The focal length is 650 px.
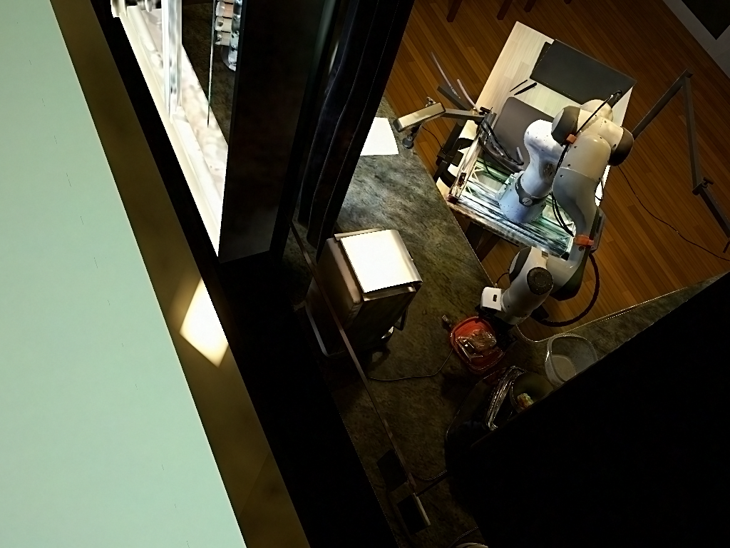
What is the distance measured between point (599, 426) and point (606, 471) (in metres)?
0.062

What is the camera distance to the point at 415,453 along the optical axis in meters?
1.730

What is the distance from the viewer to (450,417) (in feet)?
5.917

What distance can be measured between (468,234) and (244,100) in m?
2.043

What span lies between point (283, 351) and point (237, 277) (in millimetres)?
473

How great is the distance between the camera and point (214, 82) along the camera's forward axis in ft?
7.188

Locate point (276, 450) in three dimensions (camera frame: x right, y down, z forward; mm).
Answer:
(-350, 695, 2553)

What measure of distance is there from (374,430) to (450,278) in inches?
22.04

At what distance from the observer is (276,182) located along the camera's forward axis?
1.583m

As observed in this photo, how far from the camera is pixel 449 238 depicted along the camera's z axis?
6.921 feet

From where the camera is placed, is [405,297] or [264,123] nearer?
[264,123]

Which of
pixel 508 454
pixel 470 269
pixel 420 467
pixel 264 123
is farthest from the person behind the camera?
pixel 470 269

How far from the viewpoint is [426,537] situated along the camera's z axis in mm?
1630

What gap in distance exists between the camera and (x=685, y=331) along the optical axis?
2.155 feet

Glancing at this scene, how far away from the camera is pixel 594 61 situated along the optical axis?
2518 millimetres

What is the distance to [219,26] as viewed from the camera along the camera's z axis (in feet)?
6.997

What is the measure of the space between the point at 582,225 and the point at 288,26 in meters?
0.908

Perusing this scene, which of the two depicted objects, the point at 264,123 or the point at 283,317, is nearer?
the point at 264,123

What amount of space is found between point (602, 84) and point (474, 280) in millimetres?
1136

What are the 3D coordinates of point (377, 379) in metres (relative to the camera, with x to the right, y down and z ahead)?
(0.035, 0.292, 1.800)

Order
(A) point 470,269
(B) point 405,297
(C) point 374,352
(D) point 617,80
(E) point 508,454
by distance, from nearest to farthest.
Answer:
(E) point 508,454 → (B) point 405,297 → (C) point 374,352 → (A) point 470,269 → (D) point 617,80

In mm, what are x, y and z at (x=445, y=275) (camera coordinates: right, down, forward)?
(252, 3, 2035)

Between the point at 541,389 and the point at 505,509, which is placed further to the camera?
the point at 541,389
